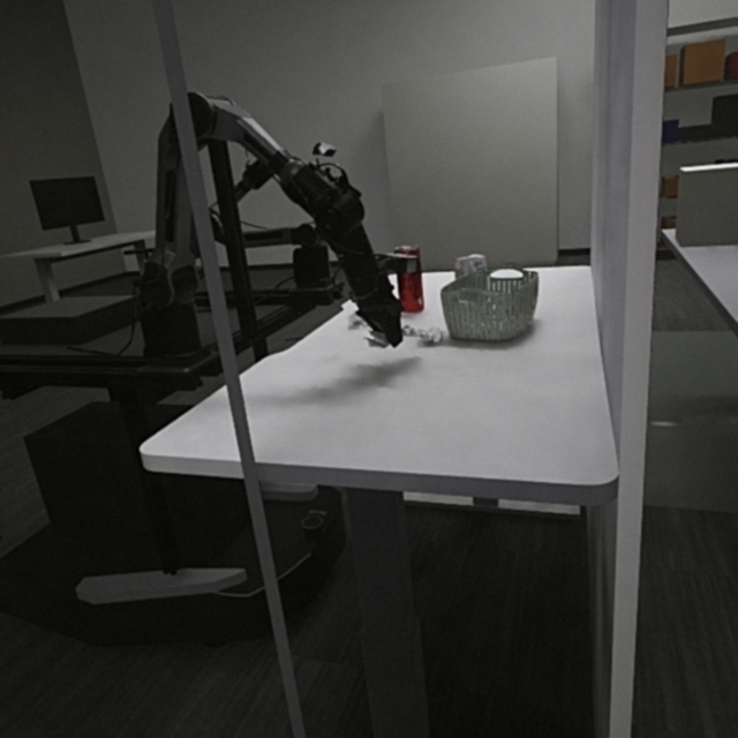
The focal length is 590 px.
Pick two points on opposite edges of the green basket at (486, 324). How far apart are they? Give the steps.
Physical span ≈ 19.0 cm
Edge pixels: (441, 303), (537, 303)
Span in pixels = 537 - 441 = 96 px
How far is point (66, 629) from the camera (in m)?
1.45
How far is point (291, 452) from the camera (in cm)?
73.3
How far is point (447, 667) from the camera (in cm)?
132.0
